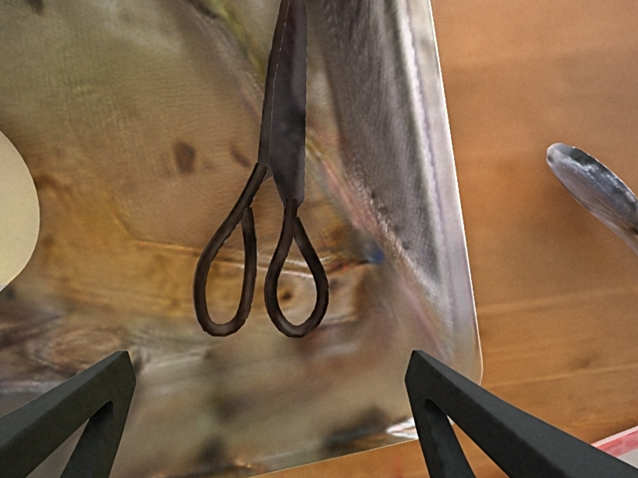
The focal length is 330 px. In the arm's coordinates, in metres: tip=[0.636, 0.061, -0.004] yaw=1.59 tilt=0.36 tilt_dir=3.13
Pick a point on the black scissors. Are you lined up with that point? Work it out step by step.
Black scissors: at (288, 141)
Spot straight below the gripper: (272, 303)
Offset right in the image ≈ 0.008 m
Offset up in the image ≈ 0.089 m
Image right, in the arm's axes = (cos(yaw), sin(yaw)) = (cos(1.59), sin(1.59)) = (-0.019, 1.000)
Image up, in the arm's axes = (-sin(yaw), cos(yaw)) = (-1.000, -0.019)
Move = offset right × image right + offset up × image up = 0.008 × (-0.019, 1.000) + 0.089 × (-1.000, -0.019) = (-0.089, 0.006) m
Target = tip + move = (0.636, 0.061) + (-0.089, 0.006) = (0.547, 0.067) m
Length of the move = √((-0.089)² + 0.006²) = 0.089 m
Lined up (within 0.02 m)? 0.089 ≥ 0.02, so no
